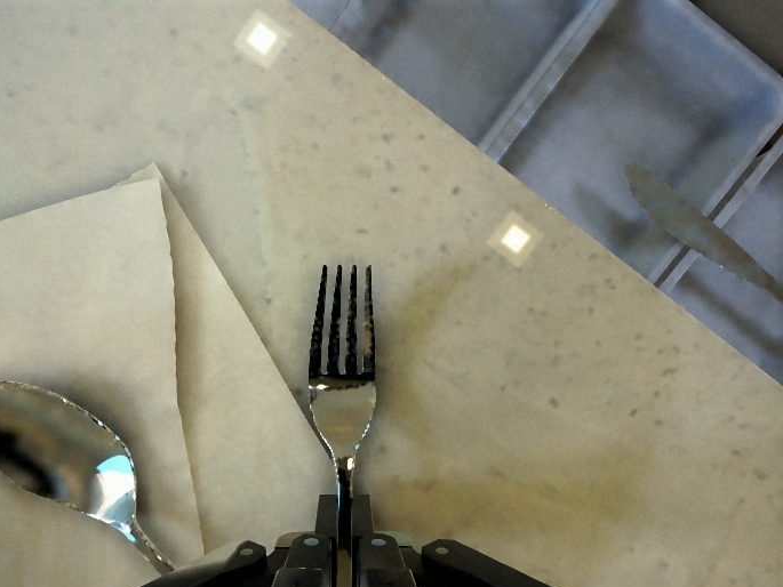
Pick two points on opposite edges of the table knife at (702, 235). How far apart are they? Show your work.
Real size ~ 1.9 cm
Edges: (692, 248), (713, 222)
Size in pixels = sqrt((713 - 692)**2 + (248 - 222)**2) = 33 px
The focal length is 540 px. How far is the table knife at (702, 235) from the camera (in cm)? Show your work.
Distance from the camera = focal length * real size / size in pixels = 540 * 1.9 / 33 = 31.1 cm
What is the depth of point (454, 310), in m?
0.209
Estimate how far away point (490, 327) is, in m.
0.209
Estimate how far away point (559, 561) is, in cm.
21.7
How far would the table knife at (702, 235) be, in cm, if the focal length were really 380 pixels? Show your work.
Distance from the camera = focal length * real size / size in pixels = 380 * 1.9 / 33 = 21.9 cm
